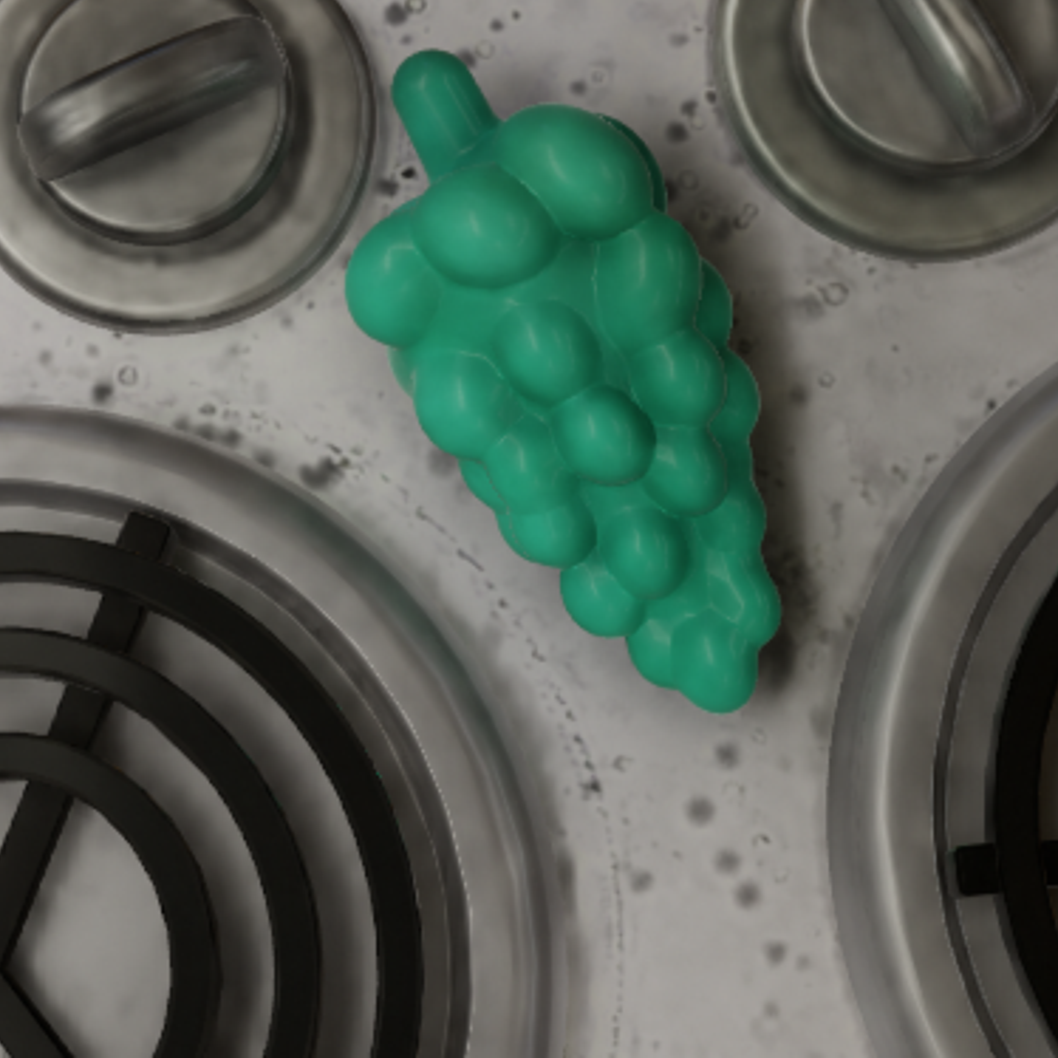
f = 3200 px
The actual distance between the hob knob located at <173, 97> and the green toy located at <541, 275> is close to 5 cm.
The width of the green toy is 4 cm.
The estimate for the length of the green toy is 8 cm.
